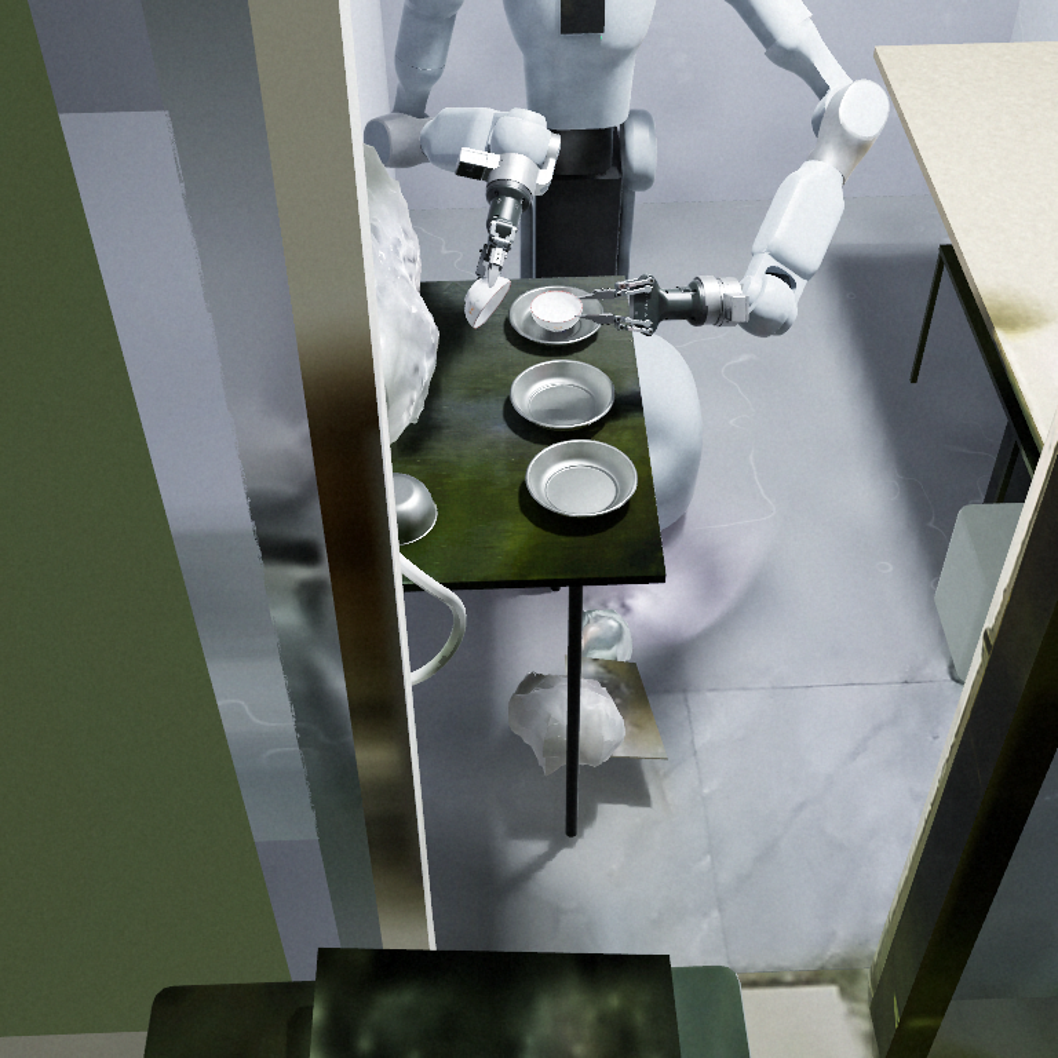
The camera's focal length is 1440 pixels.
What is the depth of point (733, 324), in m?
2.213
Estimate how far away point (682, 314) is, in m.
2.192
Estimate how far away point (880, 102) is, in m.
2.263
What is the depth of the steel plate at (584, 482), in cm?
214.7
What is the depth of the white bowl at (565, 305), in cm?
239.0
